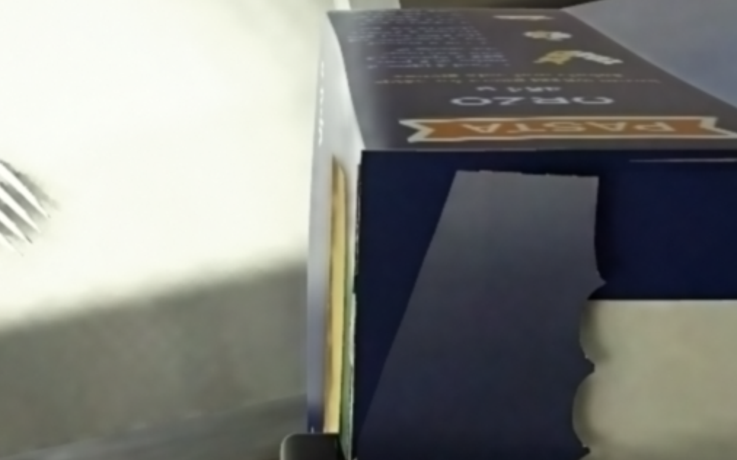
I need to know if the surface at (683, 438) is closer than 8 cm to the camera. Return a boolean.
false
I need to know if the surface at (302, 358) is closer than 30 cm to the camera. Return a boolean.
false
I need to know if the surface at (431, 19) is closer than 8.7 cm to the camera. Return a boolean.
false
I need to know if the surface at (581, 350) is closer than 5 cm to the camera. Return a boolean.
false
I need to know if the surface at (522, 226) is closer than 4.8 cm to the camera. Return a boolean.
false
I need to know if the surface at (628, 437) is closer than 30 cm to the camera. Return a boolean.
true
